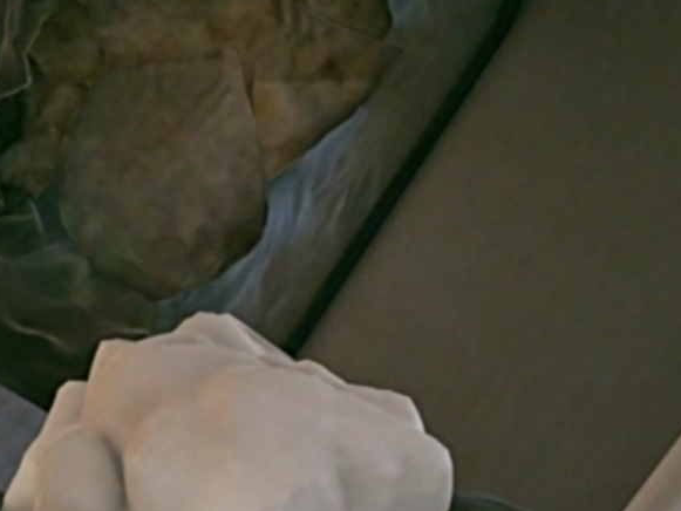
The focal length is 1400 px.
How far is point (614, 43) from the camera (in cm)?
51.8
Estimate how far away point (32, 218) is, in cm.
93.1
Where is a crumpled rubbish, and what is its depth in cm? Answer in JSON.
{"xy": [185, 155], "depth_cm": 86.6}
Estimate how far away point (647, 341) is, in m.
0.355
